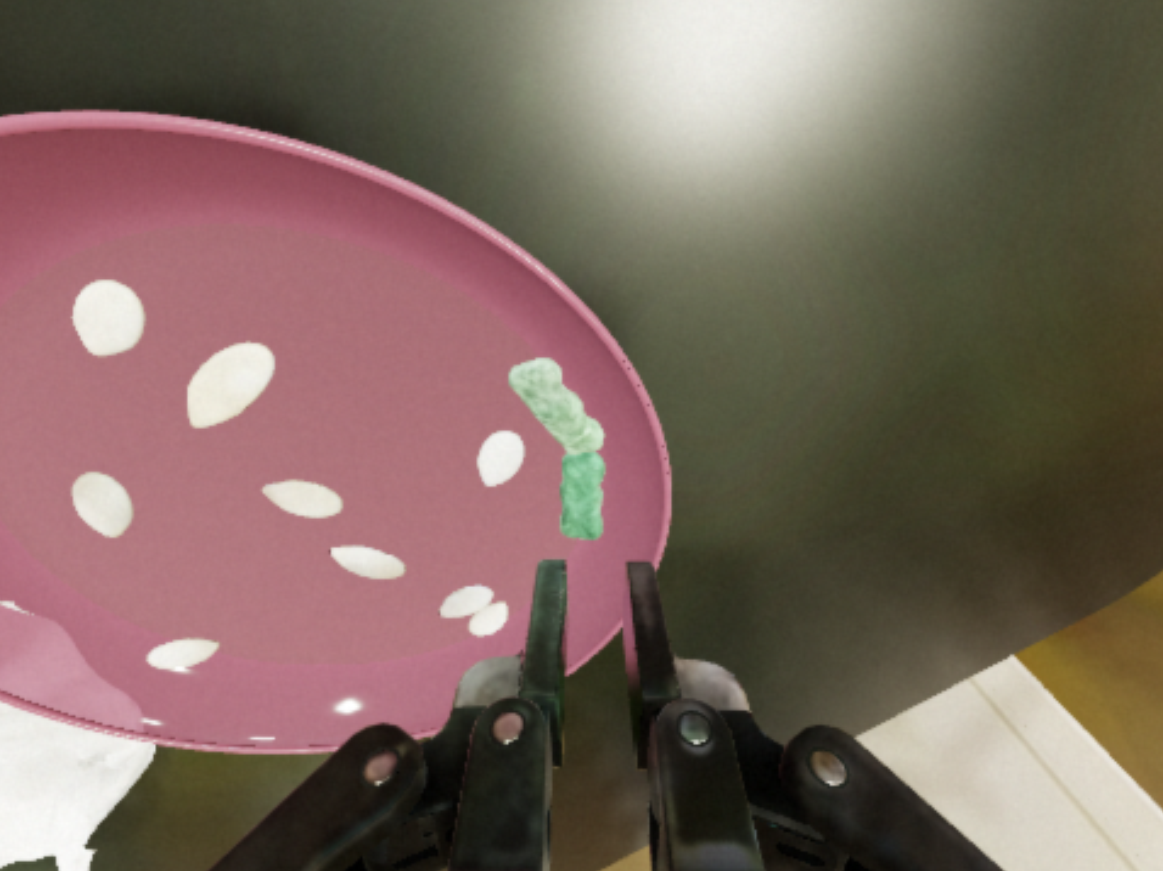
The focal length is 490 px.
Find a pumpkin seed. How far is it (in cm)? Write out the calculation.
Position in the image: (105, 497)
Edge pixels: (78, 478), (127, 527)
Apparent size = √((127 − 78)² + (527 − 478)²) = 69 px
Physical size ≈ 1.6 cm
Distance = focal length × physical size ÷ apparent size = 490 × 1.6 ÷ 69 = 11.4 cm
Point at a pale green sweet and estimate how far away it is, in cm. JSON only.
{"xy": [563, 405], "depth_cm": 11.8}
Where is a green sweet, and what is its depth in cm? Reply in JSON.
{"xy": [585, 485], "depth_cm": 13.4}
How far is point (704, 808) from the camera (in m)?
0.066
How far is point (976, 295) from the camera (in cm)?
13.5
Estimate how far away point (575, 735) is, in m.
0.236
